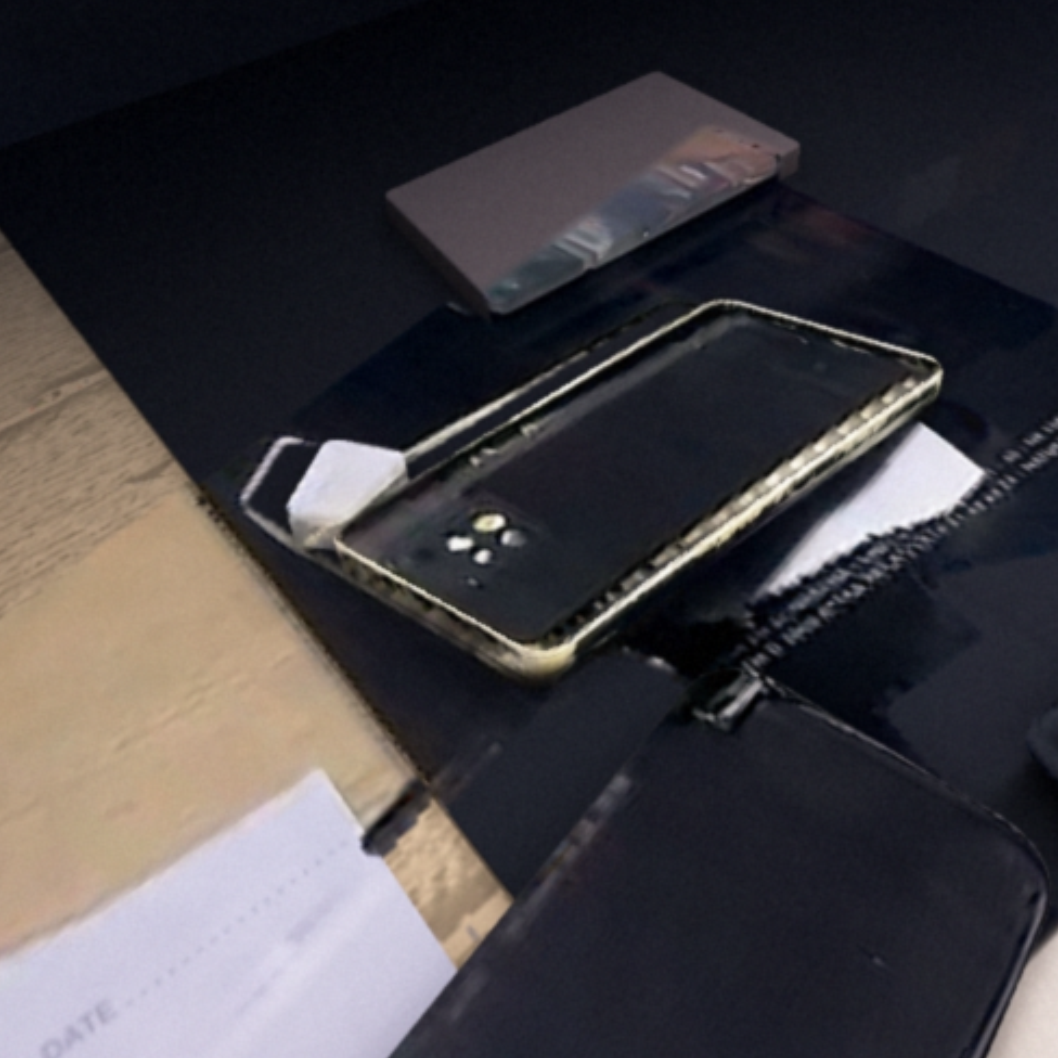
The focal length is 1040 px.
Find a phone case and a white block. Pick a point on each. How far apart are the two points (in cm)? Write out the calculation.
Phone case: pixel (527, 523), depth ~ 30.0 cm
White block: pixel (345, 478), depth ~ 31.6 cm
Offset in the image plane ~ 5.5 cm
Depth offset = 31.6 - 30.0 = 1.6 cm
Distance = sqrt(offset in the image plane**2 + depth offset**2) = sqrt(5.5**2 + 1.6**2) = 5.7 cm
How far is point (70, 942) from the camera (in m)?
0.233
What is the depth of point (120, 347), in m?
0.415
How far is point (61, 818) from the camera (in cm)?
25.9
